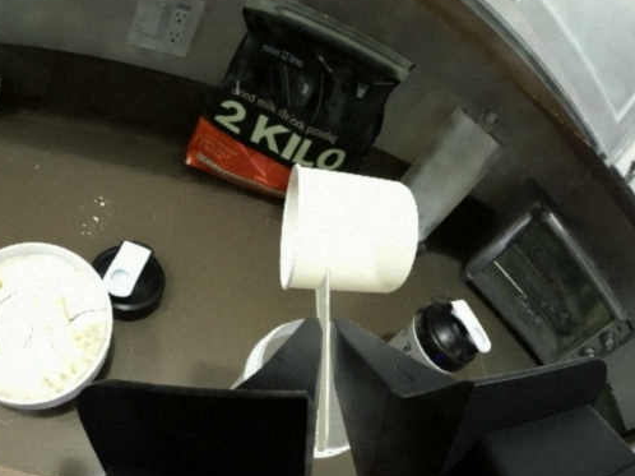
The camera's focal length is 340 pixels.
[request] what is distance of the toaster oven at x=556, y=269 to the camera
Report lengths in m.
[reply] Approximately 0.628 m
[request] Tell me how far it is between the white plastic scoop at x=375, y=232 and the paper towel roll at x=467, y=152. Report lengths in m.
[reply] Approximately 0.554 m
[request] Looking at this photo, what's the depth of the paper towel roll at x=467, y=152? Report lengths in m.
[reply] Approximately 0.574 m
[request] Say the depth of point x=270, y=4. Report lengths in m.
[reply] Approximately 0.393 m
[request] farther from camera: the creamy white food at x=14, y=345 than point x=432, y=360?
[reply] No
[request] Of the white bowl at x=17, y=249 and point x=204, y=166, which has the smaller depth?
[reply] The white bowl at x=17, y=249
[request] Between the white plastic scoop at x=375, y=232 and point x=232, y=89, which is at greater depth?
[reply] Point x=232, y=89
